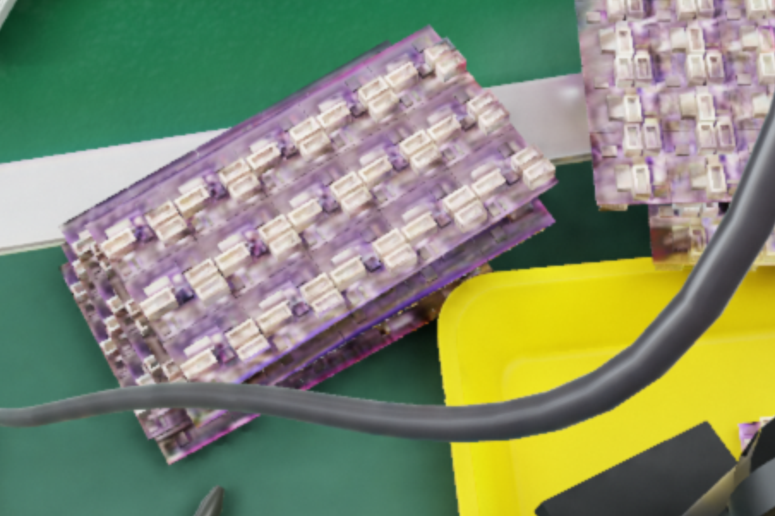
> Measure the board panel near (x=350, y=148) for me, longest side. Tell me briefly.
My estimate is 0.144 m.
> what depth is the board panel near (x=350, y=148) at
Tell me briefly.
It's roughly 0.454 m from the lens.
